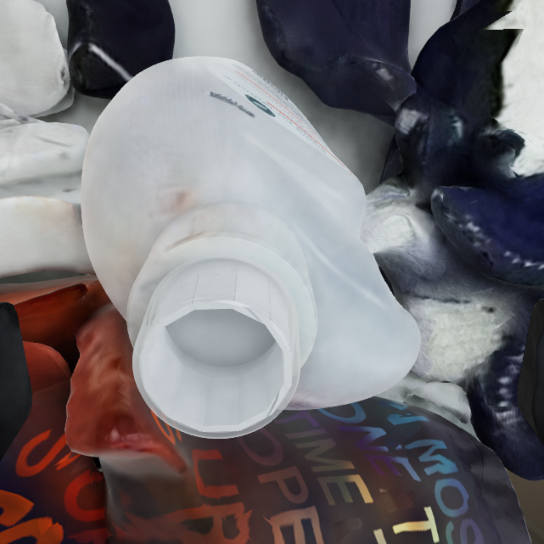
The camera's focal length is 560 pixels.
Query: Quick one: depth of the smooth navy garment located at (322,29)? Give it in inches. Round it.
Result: ~14 in
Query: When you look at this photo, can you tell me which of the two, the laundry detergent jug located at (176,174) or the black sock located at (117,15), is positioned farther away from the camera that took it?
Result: The black sock
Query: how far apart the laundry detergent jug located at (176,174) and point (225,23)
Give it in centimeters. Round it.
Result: ~24 cm
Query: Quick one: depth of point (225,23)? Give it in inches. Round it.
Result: ~15 in
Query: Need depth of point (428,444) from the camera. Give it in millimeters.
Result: ~334 mm
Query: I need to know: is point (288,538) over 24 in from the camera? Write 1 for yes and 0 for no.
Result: 0
